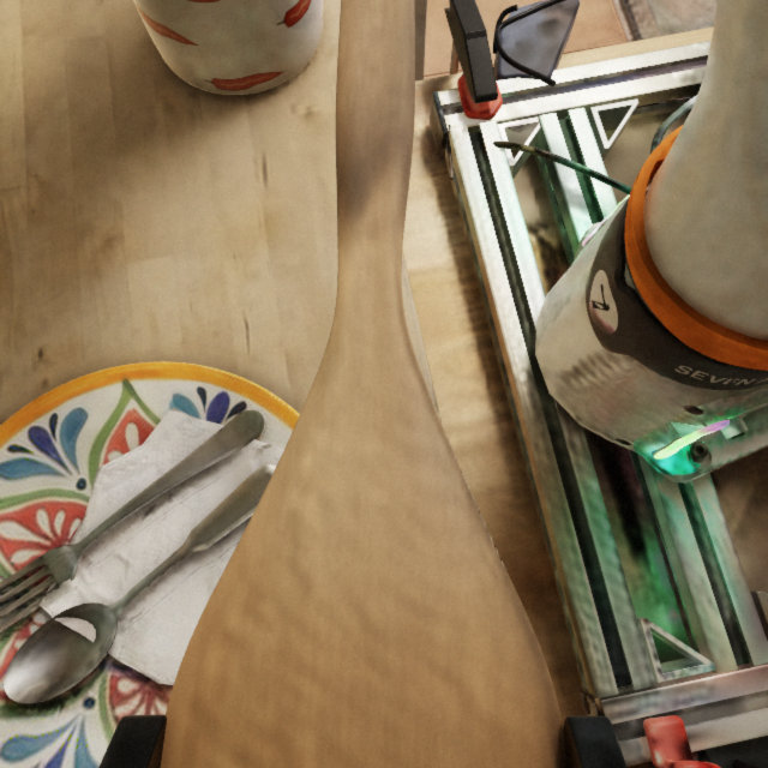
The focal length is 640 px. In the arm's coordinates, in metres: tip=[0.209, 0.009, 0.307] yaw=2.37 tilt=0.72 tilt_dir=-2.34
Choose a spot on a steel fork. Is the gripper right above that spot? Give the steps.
Steel fork: pixel (252, 423)
Spot straight below the gripper: (382, 614)
Error right in the picture ≈ -0.080 m
Error up in the picture ≈ 0.113 m
Picture right, in the arm's axes = (cos(yaw), sin(yaw)) = (cos(2.37), sin(2.37)) = (-0.717, 0.697)
Picture up, in the arm's axes = (-sin(yaw), cos(yaw)) = (-0.697, -0.717)
Move = error right × picture right + error up × picture up = -0.080 × (-0.717, 0.697) + 0.113 × (-0.697, -0.717) = (-0.021, -0.137) m
Target = tip + move = (0.209, 0.009) + (-0.021, -0.137) = (0.188, -0.128) m
Length of the move = √((-0.021)² + (-0.137)²) = 0.139 m
Lined up (within 0.02 m)? 0.139 ≥ 0.02, so no
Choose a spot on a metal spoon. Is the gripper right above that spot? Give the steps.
Metal spoon: pixel (43, 670)
Spot straight below the gripper: (382, 614)
Error right in the picture ≈ -0.192 m
Error up in the picture ≈ -0.029 m
Picture right, in the arm's axes = (cos(yaw), sin(yaw)) = (cos(2.37), sin(2.37)) = (-0.717, 0.697)
Picture up, in the arm's axes = (-sin(yaw), cos(yaw)) = (-0.697, -0.717)
Move = error right × picture right + error up × picture up = -0.192 × (-0.717, 0.697) + (-0.029) × (-0.697, -0.717) = (0.158, -0.113) m
Target = tip + move = (0.209, 0.009) + (0.158, -0.113) = (0.367, -0.104) m
Length of the move = √(0.158² + (-0.113)²) = 0.194 m
Lined up (within 0.02 m)? 0.194 ≥ 0.02, so no
